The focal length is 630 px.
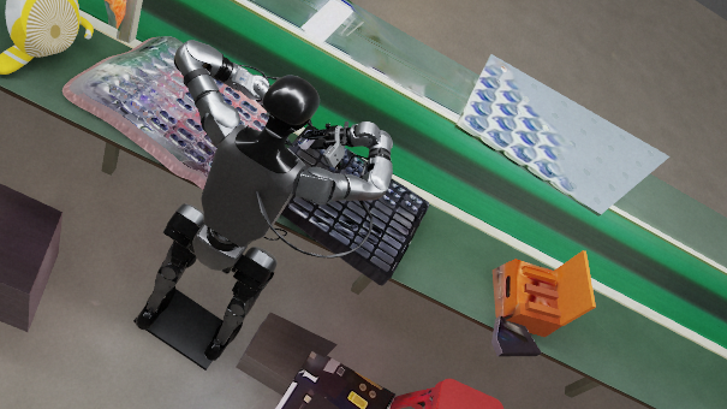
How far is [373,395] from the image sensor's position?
2.32m

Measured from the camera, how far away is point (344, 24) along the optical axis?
2.48 meters

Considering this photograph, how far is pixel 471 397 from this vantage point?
2117mm

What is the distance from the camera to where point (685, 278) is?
2.54 metres

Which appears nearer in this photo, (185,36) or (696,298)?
(185,36)

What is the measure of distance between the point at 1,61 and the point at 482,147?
161.9 centimetres

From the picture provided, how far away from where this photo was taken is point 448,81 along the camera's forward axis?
2.57 metres

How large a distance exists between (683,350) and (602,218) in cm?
57.4

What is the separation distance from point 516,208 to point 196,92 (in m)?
1.30

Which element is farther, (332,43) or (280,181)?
(332,43)

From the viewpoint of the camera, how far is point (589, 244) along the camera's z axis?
2402 mm

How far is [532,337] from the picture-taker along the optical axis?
2035 mm

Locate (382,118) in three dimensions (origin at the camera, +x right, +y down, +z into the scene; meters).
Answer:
(0.070, -0.313, 2.300)

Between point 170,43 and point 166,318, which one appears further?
point 166,318

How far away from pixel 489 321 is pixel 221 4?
56.82 inches

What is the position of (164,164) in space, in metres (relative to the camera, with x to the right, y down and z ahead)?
(-0.566, -0.114, 1.805)

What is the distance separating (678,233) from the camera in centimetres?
267.2
